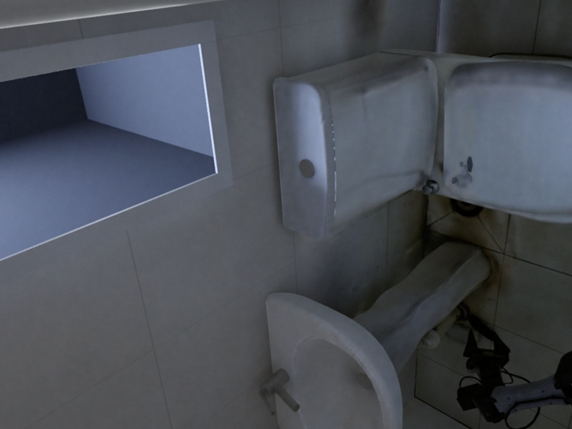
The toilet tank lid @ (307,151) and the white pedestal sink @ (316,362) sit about 604 millimetres from each other.
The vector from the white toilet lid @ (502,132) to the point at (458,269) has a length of 670 millimetres.
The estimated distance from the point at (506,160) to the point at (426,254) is 851 millimetres.
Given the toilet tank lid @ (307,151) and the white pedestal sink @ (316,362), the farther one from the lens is the white pedestal sink.
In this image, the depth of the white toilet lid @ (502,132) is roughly 1104 millimetres.
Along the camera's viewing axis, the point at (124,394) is 1050 millimetres out.
